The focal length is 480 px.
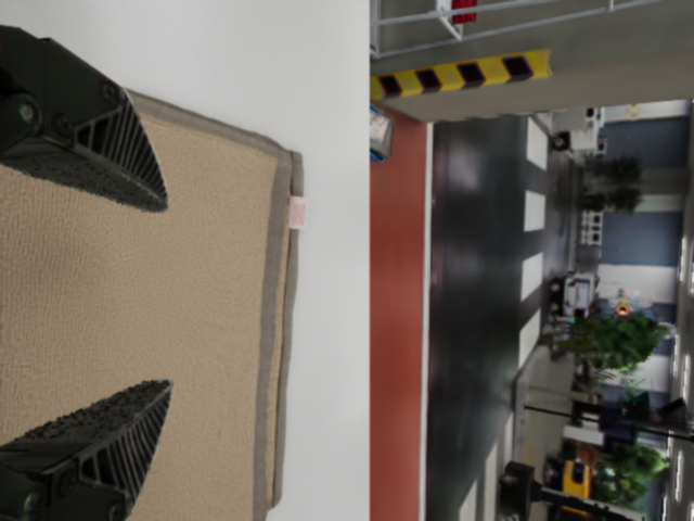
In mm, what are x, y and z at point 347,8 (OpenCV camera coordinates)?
(1, -271, 514)

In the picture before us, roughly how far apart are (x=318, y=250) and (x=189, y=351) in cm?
18.8

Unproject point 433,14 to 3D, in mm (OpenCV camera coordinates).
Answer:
(306, -871, 1697)

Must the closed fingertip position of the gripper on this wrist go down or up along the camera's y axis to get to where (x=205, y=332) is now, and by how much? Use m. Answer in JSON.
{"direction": "down", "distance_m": 0.039}

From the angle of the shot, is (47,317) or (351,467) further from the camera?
(351,467)

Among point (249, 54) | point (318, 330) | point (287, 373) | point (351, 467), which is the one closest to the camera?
point (249, 54)

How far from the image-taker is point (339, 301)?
533 mm

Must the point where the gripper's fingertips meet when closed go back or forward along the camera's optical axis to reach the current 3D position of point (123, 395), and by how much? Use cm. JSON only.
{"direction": "back", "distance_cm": 2.9}

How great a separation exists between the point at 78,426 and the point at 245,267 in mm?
246

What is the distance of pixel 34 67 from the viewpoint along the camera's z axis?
0.110 m

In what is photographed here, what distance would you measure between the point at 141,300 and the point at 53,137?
7.94 inches

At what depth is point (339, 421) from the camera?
0.547 m

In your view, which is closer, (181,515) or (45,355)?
(45,355)

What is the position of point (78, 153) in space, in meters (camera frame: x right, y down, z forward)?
(-0.071, -0.028, 0.127)

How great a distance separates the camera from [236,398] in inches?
15.09

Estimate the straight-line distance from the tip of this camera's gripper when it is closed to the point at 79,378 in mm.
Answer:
114

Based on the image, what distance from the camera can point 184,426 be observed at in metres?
0.336

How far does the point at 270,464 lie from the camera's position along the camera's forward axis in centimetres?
43.1

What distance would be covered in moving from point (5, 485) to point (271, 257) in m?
0.314

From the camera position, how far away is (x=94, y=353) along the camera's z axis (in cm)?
27.4

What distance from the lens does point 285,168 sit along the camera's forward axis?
0.410 metres

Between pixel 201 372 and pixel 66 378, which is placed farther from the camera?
pixel 201 372

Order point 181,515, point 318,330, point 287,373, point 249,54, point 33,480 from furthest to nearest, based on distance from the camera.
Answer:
point 318,330
point 287,373
point 249,54
point 181,515
point 33,480

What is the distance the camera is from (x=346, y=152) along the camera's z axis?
1.732 feet

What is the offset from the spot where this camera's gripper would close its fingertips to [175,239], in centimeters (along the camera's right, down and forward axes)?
(-4.1, -2.8, 12.0)

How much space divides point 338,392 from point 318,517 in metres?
0.132

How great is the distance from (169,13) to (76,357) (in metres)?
0.226
